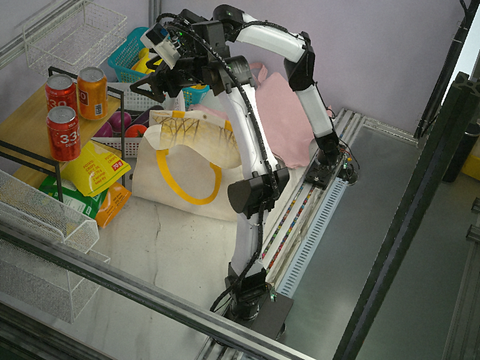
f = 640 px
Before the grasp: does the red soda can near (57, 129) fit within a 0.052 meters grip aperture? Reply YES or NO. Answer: NO
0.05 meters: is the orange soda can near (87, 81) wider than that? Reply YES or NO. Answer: YES
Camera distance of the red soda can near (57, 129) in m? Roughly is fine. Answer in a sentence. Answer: The red soda can near (57, 129) is at a depth of 1.3 meters.
